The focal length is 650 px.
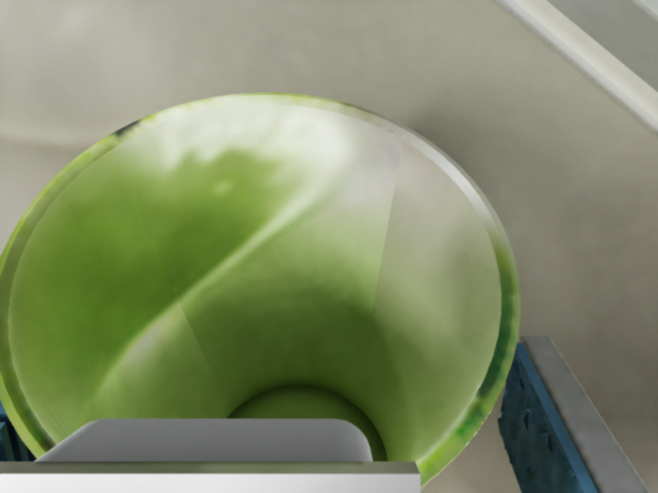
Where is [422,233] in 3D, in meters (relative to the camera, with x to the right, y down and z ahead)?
(0.018, -0.003, 0.123)

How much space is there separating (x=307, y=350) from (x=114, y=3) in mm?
141

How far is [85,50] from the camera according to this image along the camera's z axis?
0.743 ft

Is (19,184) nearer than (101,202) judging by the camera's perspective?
No

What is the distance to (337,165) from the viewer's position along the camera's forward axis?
0.415 feet

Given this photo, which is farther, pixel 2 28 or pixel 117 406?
pixel 2 28

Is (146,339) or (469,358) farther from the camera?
(146,339)

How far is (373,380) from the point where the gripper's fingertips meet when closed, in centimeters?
5.2

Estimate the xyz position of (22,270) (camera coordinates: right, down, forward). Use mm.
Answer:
(-46, 4, 97)

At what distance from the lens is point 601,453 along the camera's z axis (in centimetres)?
9.8

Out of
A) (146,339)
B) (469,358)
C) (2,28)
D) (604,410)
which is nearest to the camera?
(469,358)

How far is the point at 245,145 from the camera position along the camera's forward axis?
125 mm

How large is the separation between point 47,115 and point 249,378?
0.116 m

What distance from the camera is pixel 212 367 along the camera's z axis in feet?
0.575

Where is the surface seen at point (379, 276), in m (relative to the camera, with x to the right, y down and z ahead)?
(0.011, 0.007, 0.146)

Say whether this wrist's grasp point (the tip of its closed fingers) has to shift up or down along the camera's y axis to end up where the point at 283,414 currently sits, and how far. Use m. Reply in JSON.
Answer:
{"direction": "down", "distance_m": 0.023}

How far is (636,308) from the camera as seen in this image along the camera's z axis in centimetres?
21.2

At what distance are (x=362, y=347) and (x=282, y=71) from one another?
104 millimetres

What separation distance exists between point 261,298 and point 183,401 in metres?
0.034

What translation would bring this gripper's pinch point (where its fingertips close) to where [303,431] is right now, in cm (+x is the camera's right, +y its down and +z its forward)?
(0.7, -1.5, -8.6)

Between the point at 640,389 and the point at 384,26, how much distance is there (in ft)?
0.482

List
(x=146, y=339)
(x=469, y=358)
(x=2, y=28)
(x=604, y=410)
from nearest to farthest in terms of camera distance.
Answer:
(x=469, y=358) → (x=146, y=339) → (x=604, y=410) → (x=2, y=28)

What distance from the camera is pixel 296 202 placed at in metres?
0.138

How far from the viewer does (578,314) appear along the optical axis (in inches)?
8.33

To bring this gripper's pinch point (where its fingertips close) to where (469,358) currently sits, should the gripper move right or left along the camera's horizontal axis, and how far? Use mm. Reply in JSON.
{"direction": "right", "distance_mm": 32}

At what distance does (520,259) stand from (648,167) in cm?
5.4

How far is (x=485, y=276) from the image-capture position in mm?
103
